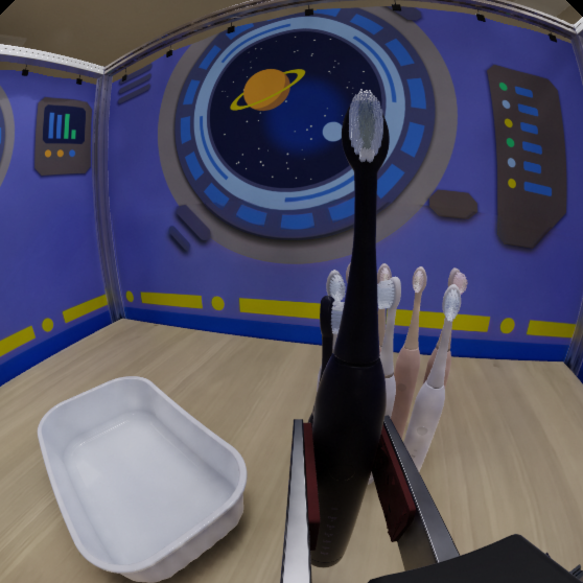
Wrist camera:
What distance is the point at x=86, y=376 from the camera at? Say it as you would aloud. Four hundred thirteen millimetres
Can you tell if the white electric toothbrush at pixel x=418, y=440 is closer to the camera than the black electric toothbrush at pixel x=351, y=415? No
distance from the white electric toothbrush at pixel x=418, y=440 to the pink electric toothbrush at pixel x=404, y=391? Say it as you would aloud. Sixty millimetres
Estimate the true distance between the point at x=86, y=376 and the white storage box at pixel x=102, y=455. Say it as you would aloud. Two hundred thirty-four millimetres
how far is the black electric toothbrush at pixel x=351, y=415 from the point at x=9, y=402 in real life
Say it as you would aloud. Five hundred ninety-two millimetres
